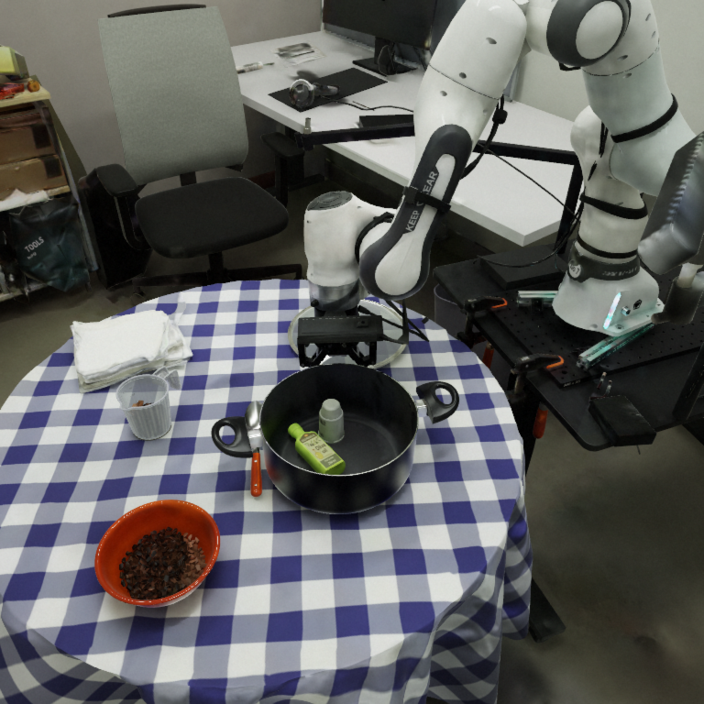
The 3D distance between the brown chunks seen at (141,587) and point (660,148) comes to 39.1 in.
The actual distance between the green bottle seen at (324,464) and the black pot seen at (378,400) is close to 6.3 in.
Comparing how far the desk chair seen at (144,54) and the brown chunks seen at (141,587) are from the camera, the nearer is the brown chunks.
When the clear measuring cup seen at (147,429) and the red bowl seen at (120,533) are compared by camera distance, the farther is the clear measuring cup.
